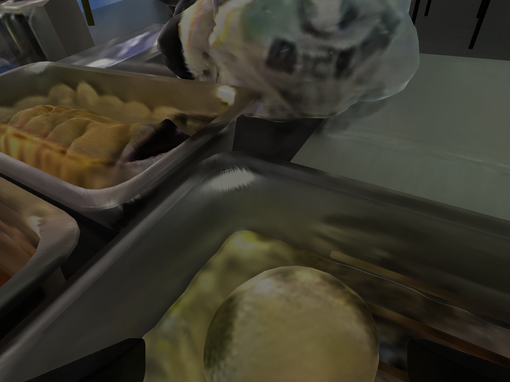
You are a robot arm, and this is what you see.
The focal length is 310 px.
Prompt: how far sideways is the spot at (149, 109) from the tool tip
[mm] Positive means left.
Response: +118

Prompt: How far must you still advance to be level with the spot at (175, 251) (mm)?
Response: 78

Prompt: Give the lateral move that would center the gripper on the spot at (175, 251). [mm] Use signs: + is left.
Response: +47

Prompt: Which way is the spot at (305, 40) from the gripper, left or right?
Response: right

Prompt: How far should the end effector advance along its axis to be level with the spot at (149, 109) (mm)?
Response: 245

